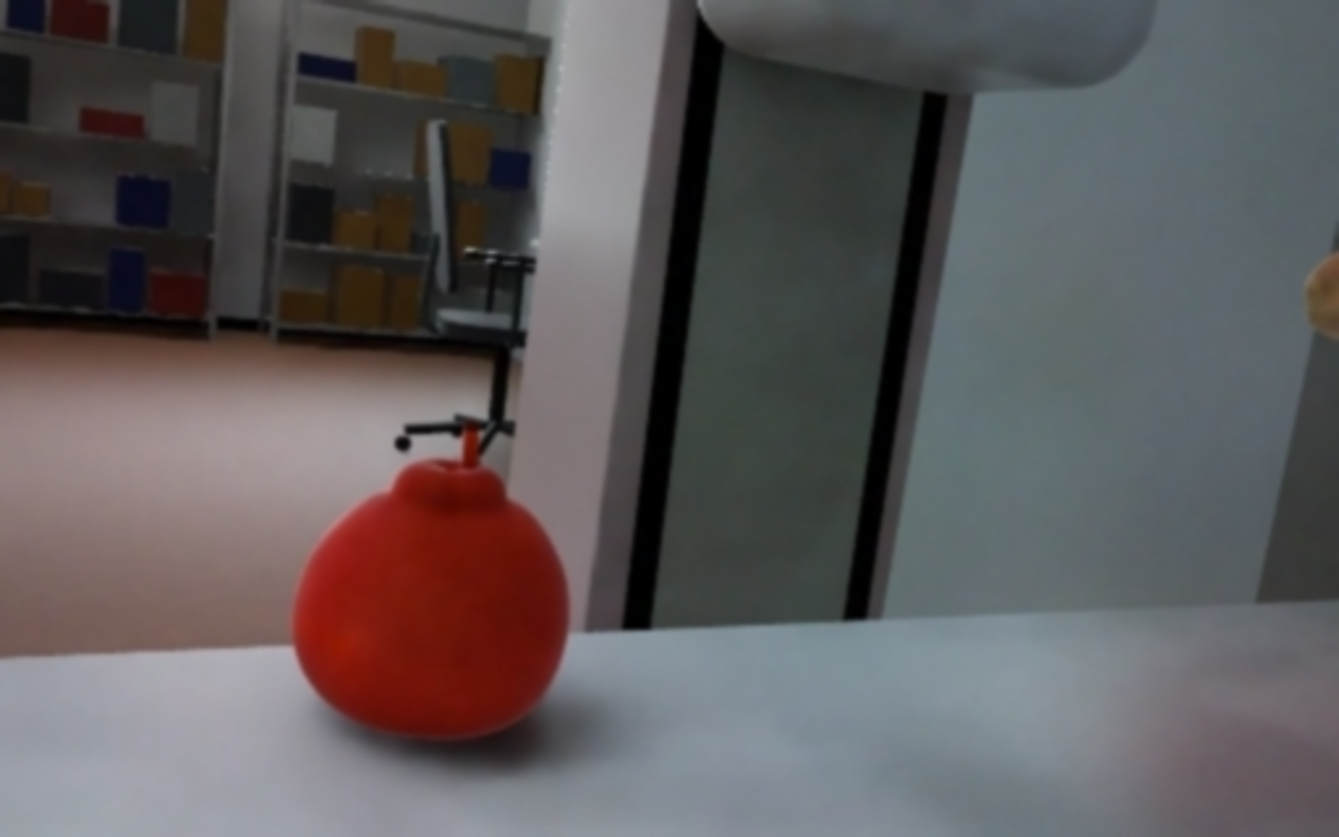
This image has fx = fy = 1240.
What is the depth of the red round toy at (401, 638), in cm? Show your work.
Actual size ≈ 8.1 cm
Opposite edges: (323, 698), (543, 531)
Apparent size = √((543 - 323)² + (698 - 531)²) = 276 px
Depth = focal length × actual size / apparent size = 1240 × 8.1 / 276 = 36.4 cm
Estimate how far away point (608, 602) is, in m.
0.751
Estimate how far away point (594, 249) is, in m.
0.763
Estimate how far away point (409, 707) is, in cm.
35.2
